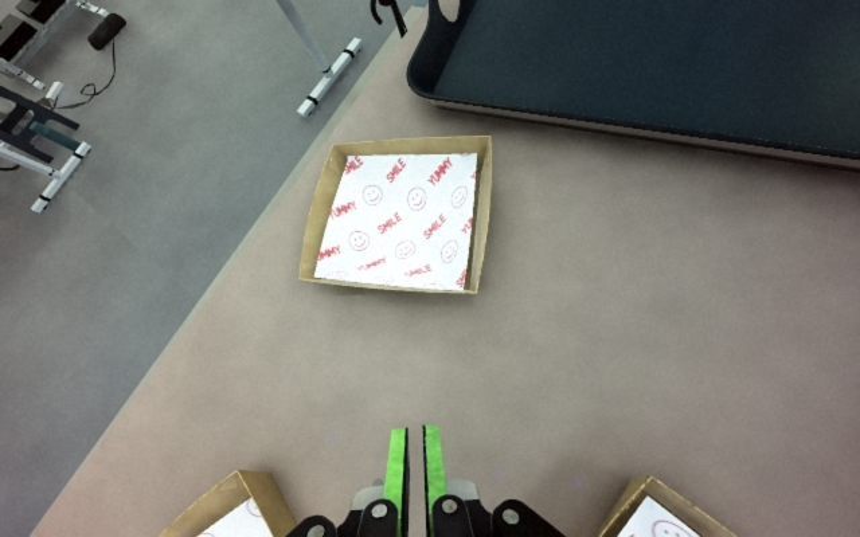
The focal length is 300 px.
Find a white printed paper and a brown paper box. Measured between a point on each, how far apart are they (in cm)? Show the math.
White printed paper: at (379, 240), depth ≈ 26.8 cm
Brown paper box: at (324, 196), depth ≈ 26.6 cm
Offset in the image plane ≈ 6.2 cm
Depth offset = 26.8 - 26.6 = 0.2 cm
Total distance = √(offset in the image plane² + depth offset²) = √(6.2² + 0.2²) = 6.2 cm
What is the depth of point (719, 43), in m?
0.244
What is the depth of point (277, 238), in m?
0.300
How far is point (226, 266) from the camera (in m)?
1.479
